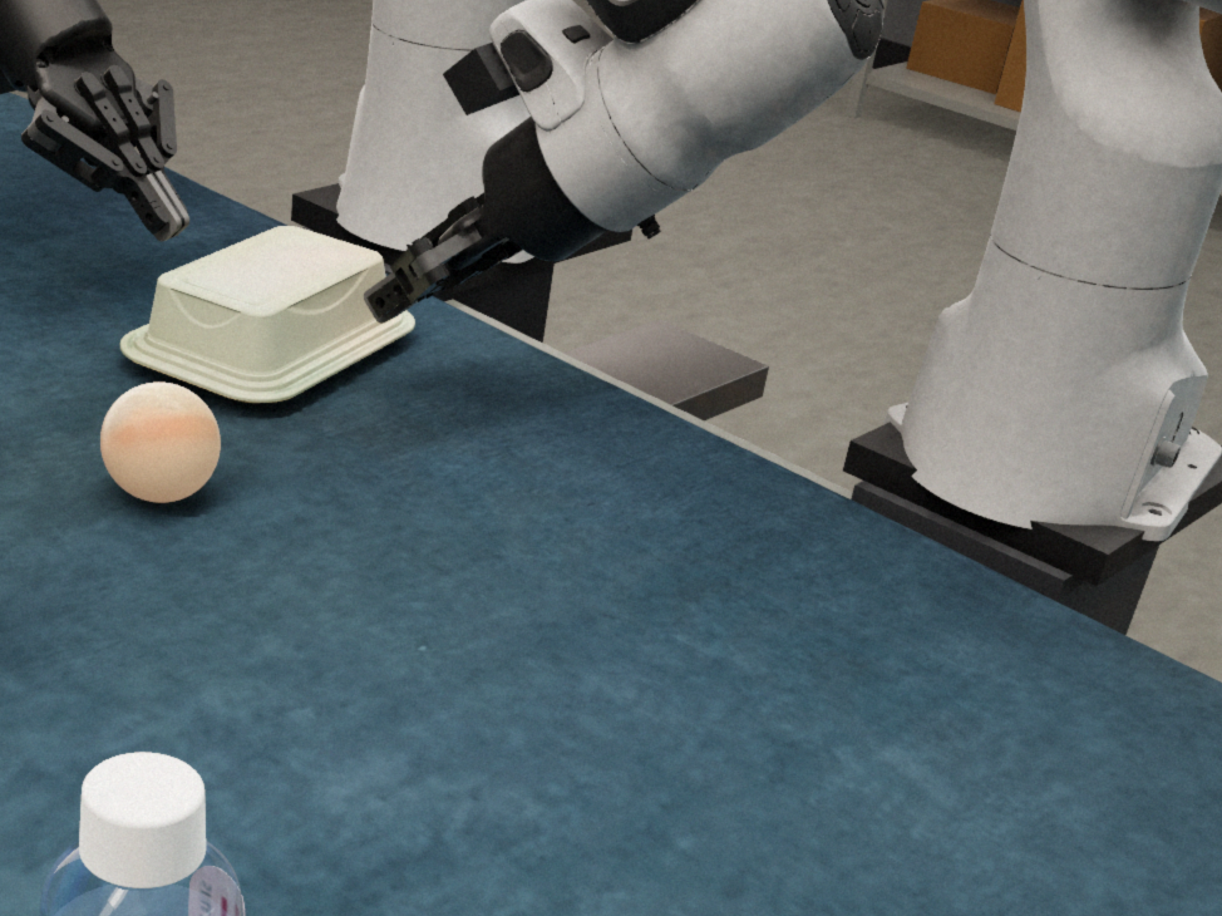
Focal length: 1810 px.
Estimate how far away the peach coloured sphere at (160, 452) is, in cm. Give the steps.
Real span ≈ 6.3 cm
Opposite edges: (160, 383), (160, 503)
Span in the image = 503 - 383 = 120 px
Depth = focal length * real span / span in the image = 1810 * 6.3 / 120 = 95.0 cm
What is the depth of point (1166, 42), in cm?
95.2
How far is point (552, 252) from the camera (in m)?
1.01
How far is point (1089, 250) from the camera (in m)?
0.96
